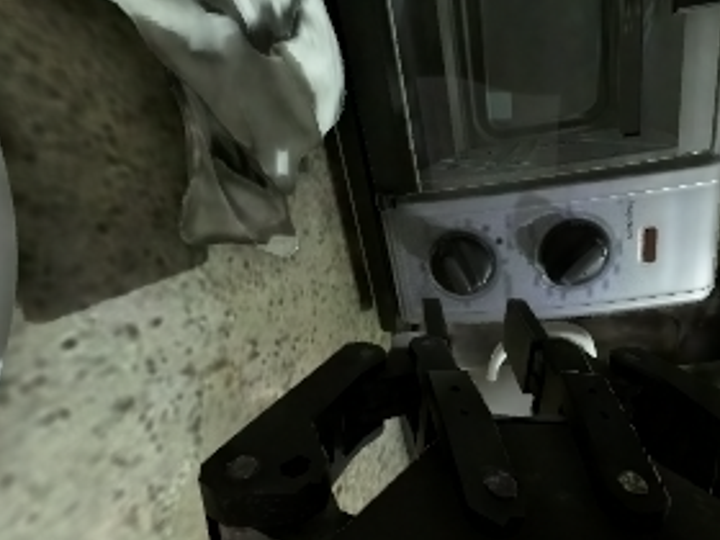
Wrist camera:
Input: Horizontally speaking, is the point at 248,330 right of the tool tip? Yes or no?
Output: No
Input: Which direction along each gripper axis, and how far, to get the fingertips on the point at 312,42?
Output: 6.5 cm left, then 11.0 cm up, then 4.7 cm forward
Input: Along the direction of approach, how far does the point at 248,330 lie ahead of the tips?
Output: 0.9 cm
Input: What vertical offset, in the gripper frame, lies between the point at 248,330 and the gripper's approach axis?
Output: 0.7 cm down
